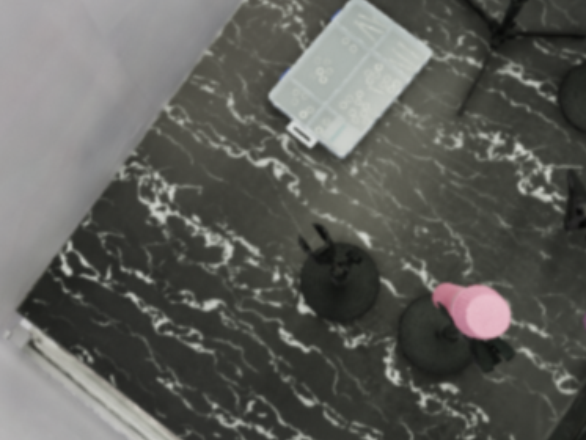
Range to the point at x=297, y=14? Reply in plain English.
The point at x=297, y=14 sits 124.2 cm from the camera.
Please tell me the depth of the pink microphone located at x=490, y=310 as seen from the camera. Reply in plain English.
In camera coordinates, the pink microphone located at x=490, y=310 has a depth of 70.3 cm.
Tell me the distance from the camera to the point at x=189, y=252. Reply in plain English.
The z-distance from the camera to the point at x=189, y=252 is 120.0 cm.
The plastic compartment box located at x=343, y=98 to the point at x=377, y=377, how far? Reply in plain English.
The plastic compartment box located at x=343, y=98 and the point at x=377, y=377 are 39.9 cm apart.
